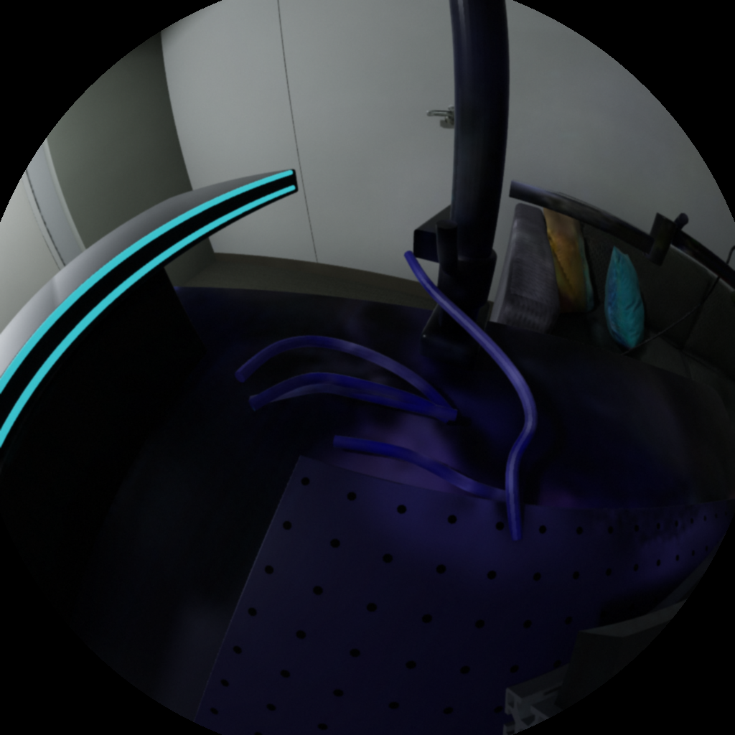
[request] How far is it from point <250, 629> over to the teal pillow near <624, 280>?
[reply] 35.7 inches.
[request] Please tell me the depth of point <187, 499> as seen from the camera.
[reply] 5.2 inches.
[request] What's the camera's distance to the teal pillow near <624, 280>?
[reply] 18.3 inches.
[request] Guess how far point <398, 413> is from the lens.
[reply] 6.7 inches.
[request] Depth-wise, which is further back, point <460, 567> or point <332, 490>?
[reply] Point <332, 490>.
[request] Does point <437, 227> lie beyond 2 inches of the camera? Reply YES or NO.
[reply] YES.
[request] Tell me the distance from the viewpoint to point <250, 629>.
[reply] 3.0 inches.
